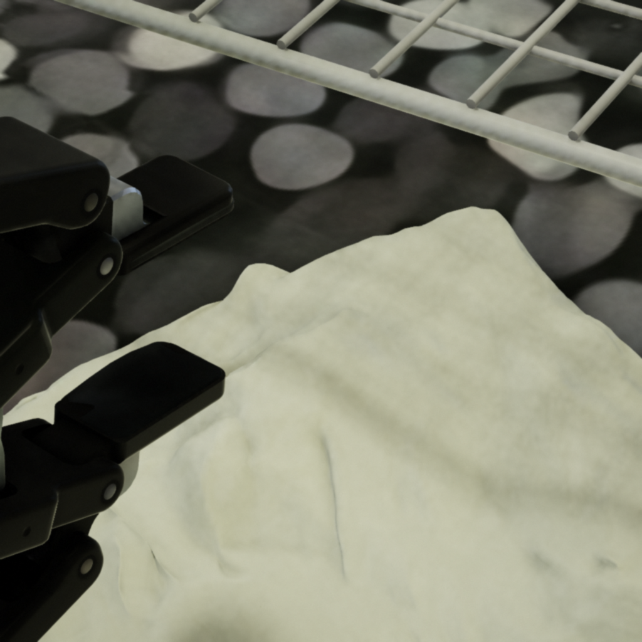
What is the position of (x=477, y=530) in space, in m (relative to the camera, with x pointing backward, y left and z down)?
(-0.543, -0.044, 0.059)

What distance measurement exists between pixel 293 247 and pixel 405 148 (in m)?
0.08

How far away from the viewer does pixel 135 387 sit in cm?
45.2

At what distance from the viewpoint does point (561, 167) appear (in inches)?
27.47

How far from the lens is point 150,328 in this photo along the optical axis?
62.5 centimetres

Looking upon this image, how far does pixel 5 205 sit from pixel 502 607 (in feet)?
0.71

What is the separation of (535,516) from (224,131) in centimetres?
24.2

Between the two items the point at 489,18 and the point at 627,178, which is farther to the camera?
the point at 489,18

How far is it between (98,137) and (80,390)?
0.29m

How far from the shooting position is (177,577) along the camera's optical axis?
545mm

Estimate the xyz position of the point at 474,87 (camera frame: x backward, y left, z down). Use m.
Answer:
(-0.748, -0.059, -0.090)

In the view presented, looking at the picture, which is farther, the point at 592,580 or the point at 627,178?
the point at 592,580

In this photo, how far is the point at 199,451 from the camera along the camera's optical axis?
55.6cm

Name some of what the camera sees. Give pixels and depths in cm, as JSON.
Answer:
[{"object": "white wire shelf rack", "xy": [296, 68], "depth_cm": 48.3}]

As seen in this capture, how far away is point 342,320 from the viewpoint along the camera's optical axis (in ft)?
1.91

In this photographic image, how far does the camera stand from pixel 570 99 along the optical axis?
741 millimetres

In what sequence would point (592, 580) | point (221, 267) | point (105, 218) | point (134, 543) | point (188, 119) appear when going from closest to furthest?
point (105, 218), point (592, 580), point (134, 543), point (221, 267), point (188, 119)

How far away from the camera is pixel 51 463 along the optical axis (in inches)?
16.71
